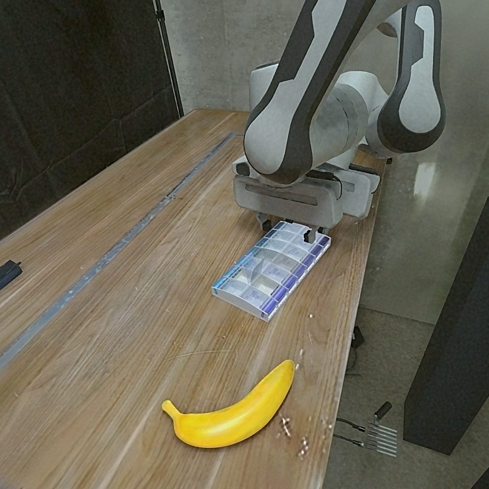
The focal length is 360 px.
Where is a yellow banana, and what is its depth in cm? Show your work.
Pixel: (227, 432)
Edge pixels: (174, 430), (287, 392)
Apparent span = √((287 − 174)² + (430 − 392)²) = 119 px
True span ≈ 13.8 cm
Distance from the camera = focal length × true span / apparent span = 360 × 13.8 / 119 = 41.7 cm
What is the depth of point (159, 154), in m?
1.096
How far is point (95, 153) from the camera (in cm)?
101.1
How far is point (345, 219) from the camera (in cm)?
76.4
